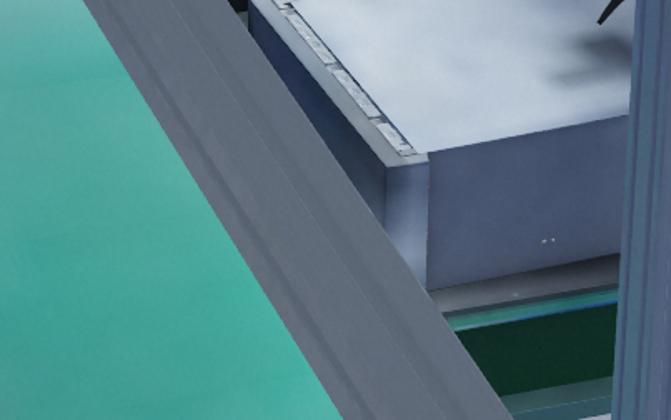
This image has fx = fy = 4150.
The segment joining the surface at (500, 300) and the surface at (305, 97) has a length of 0.3 m.
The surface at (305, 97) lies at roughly 4.1 m from the camera.
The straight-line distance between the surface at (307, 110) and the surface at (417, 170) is 0.2 m.
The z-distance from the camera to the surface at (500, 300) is 4.0 m.
